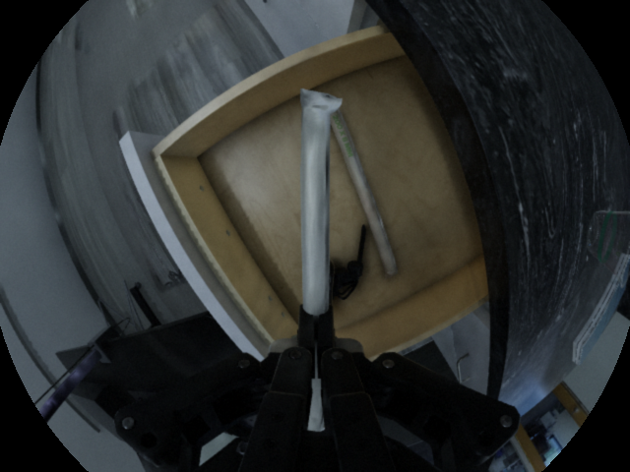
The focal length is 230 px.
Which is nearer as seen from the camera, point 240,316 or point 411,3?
point 411,3

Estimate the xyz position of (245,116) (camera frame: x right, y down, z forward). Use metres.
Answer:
(-0.080, -0.139, 0.228)

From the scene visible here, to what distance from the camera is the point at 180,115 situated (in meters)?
0.86

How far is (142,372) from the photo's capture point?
345mm

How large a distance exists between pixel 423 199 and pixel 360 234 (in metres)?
0.10

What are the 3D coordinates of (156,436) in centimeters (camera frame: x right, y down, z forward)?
(-4.3, 5.5, 3.3)

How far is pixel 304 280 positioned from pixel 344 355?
1.65 inches

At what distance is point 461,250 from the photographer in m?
0.29

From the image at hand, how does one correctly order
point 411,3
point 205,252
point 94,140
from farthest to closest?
point 94,140 > point 205,252 > point 411,3

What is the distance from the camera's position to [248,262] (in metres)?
0.28

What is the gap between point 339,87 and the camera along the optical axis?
9.34 inches

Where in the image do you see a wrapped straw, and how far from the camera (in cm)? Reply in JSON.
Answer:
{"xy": [359, 178], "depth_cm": 25.8}

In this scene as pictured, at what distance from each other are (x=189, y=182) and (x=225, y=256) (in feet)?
0.31

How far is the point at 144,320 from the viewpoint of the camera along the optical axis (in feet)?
3.96

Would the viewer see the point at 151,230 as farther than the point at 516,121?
Yes

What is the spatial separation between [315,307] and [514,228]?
16.4 centimetres

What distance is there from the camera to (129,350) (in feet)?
1.07

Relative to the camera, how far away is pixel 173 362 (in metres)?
0.32
